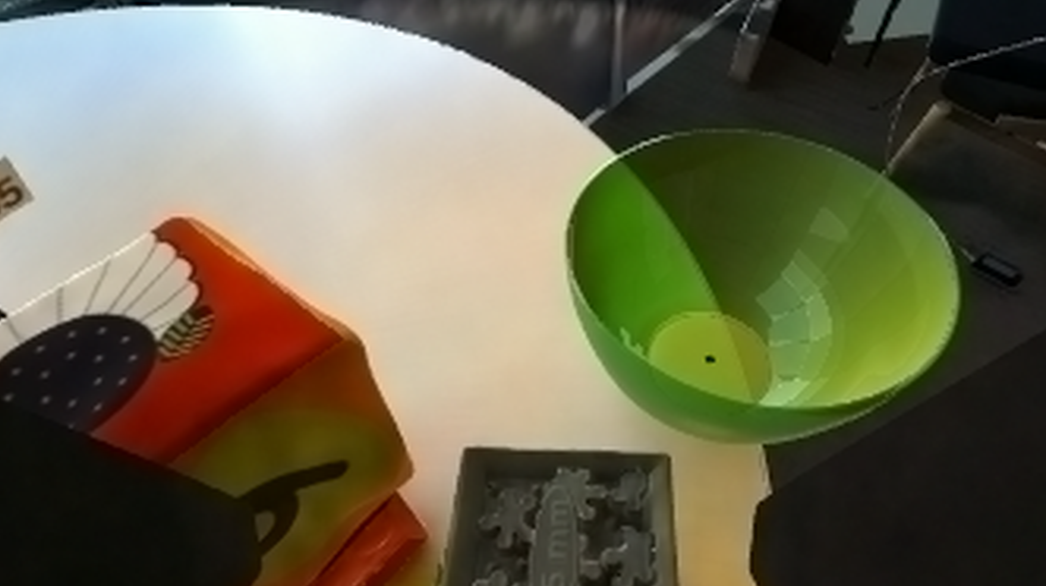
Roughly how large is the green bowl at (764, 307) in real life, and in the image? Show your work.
True size ≈ 15.2 cm
Opposite edges: (571, 286), (960, 286)
Apparent size = 960 − 571 = 389 px
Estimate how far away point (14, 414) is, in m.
0.05
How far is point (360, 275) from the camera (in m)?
0.33
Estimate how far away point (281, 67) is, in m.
0.46
